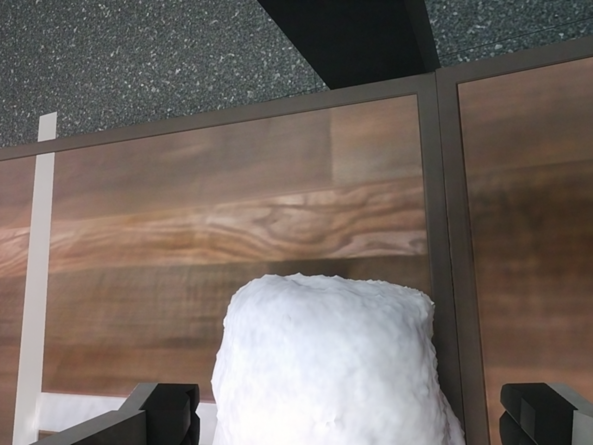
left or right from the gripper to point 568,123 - right
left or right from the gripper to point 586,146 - right
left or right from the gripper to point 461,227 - right
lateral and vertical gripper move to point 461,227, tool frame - 0.072m right, 0.035m up
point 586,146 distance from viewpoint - 0.230m
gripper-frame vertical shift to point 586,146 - 0.075m up
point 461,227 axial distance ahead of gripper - 0.127m
